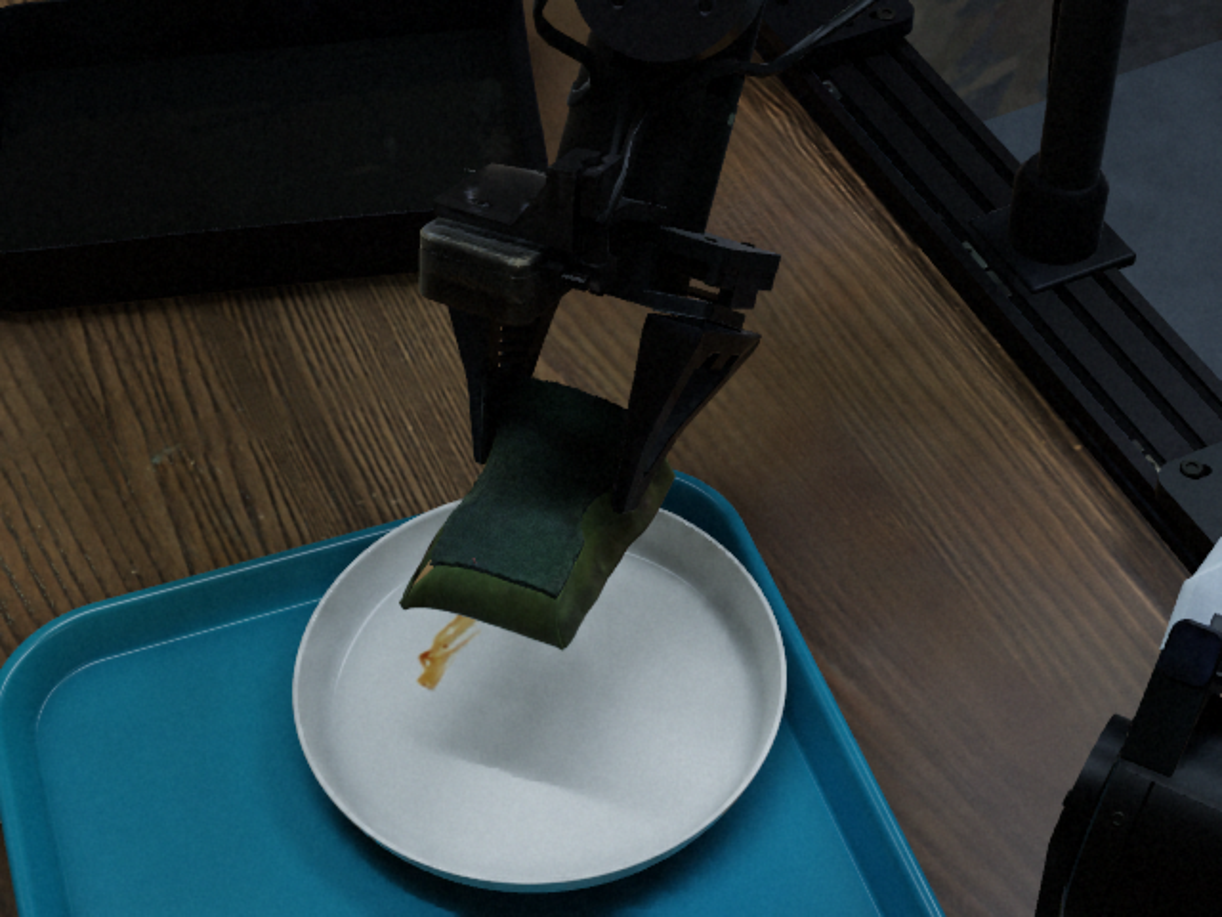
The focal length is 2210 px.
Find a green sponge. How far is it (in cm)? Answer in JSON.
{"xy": [524, 549], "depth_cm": 75.0}
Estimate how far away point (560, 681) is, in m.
0.845
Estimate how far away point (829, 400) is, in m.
0.951
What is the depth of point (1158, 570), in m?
0.883
